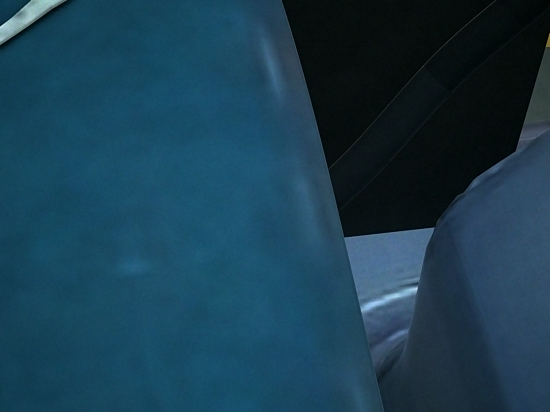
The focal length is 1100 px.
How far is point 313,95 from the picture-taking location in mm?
535

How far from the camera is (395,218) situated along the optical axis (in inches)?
24.62

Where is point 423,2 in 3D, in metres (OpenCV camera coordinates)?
(0.067, -0.093, 0.497)

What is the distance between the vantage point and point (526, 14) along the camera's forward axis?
391 millimetres

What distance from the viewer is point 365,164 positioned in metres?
0.414

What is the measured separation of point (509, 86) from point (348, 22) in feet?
0.331

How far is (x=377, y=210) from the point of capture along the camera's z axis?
0.617 metres

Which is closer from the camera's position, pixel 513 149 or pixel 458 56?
pixel 458 56

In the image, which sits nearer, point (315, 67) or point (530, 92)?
point (315, 67)

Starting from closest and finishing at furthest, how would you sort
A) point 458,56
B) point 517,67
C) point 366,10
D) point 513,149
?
point 458,56
point 366,10
point 517,67
point 513,149

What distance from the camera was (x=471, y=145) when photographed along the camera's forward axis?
0.583m

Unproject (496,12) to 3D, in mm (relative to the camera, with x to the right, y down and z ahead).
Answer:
(79, -70, 393)

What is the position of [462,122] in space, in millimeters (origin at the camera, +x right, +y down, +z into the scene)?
(97, -43, 567)

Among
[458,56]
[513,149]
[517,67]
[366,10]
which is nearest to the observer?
[458,56]

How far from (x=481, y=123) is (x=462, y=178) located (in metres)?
0.045

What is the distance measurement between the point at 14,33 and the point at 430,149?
36.3cm

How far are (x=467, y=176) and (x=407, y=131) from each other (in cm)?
20.1

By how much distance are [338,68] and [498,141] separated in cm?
11.3

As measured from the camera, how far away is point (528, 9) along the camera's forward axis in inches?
15.34

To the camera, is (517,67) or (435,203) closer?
(517,67)

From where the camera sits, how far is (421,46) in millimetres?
519

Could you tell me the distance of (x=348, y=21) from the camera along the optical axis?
49.9 centimetres

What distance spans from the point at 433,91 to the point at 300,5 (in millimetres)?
105
